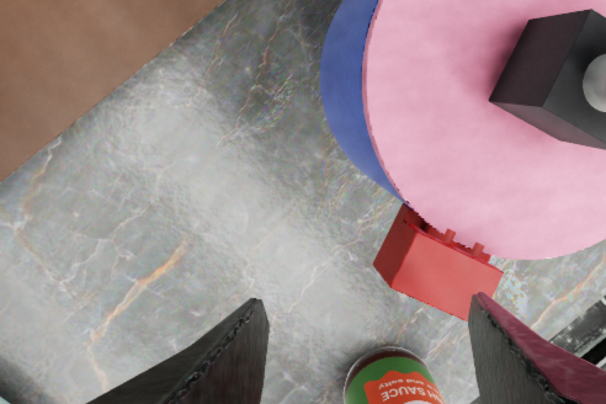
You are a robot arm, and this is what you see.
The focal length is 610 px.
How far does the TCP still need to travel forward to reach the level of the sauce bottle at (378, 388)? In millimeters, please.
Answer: roughly 68 millimeters
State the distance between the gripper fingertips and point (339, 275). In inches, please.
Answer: roughly 7.6 inches
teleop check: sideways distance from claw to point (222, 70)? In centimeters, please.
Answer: 6.6 centimeters to the left
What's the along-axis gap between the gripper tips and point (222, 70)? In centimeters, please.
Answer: roughly 16.5 centimeters
